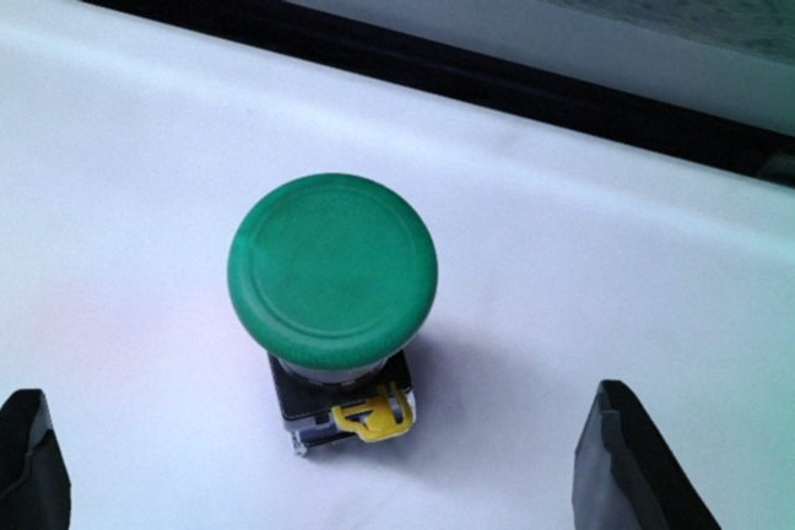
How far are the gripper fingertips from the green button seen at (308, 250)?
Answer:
0.052 m.
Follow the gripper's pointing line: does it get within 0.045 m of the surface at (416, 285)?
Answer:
Yes.
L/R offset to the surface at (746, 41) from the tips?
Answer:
0.090 m right.
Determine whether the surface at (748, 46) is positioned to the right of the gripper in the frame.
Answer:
Yes.
